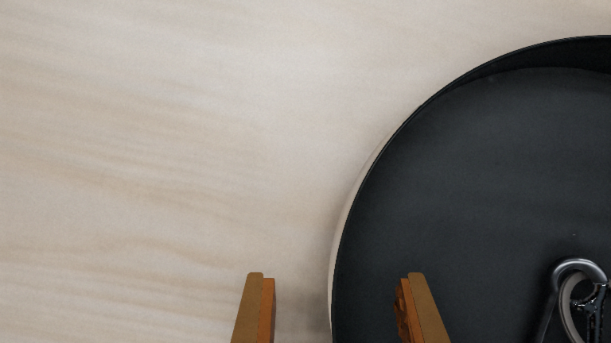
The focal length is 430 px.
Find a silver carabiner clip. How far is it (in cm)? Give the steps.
Pixel: (582, 263)
Edges: (565, 333), (578, 254)
Apparent span = sqrt((578 - 565)**2 + (333 - 254)**2) = 80 px
True span ~ 2.5 cm
Distance = focal length * true span / apparent span = 430 * 2.5 / 80 = 13.4 cm
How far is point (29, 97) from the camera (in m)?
0.150
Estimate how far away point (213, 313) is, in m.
0.149
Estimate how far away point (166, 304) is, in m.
0.150
